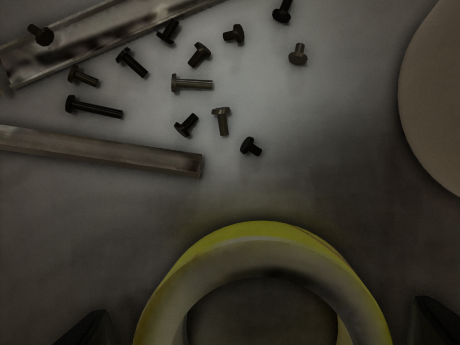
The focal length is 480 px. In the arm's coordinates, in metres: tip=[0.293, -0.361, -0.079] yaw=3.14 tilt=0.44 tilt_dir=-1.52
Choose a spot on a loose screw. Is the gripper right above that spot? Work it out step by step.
Loose screw: pixel (166, 37)
Going straight down, the gripper lands at: (258, 307)
Offset right in the picture: about -0.017 m
Offset up in the picture: about 0.062 m
Picture right, in the arm's axes = (cos(yaw), sin(yaw)) = (cos(3.14), sin(3.14)) = (-1.000, 0.002)
Picture up, in the arm's axes = (-sin(yaw), cos(yaw)) = (-0.002, -1.000)
Move = offset right * picture right + offset up * picture up = -0.017 * (-1.000, 0.002) + 0.062 * (-0.002, -1.000) = (0.017, -0.062) m
New position = tip + move = (0.293, -0.361) + (0.017, -0.062) = (0.310, -0.423) m
Distance to move = sqrt(0.017^2 + (-0.062)^2) = 0.064 m
Lined up (within 0.02 m)? 0.064 >= 0.02, so no
